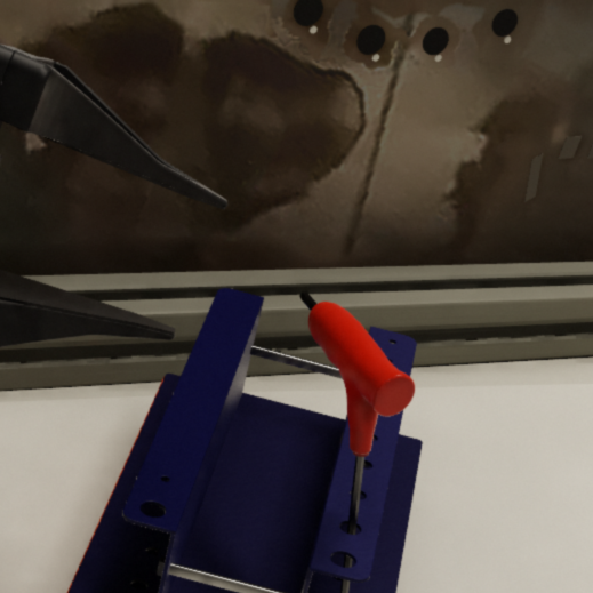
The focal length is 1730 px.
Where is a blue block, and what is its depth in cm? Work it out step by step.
Location: (239, 569)
Edge pixels: (119, 477), (403, 551)
Size in pixels = √((403 − 119)² + (551 − 477)²) = 293 px
Real size ≈ 12.2 cm
Depth = focal length × real size / size in pixels = 1730 × 12.2 / 293 = 72.0 cm
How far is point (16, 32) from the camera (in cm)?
77.0
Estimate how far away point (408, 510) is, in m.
0.75
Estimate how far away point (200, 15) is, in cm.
80.6
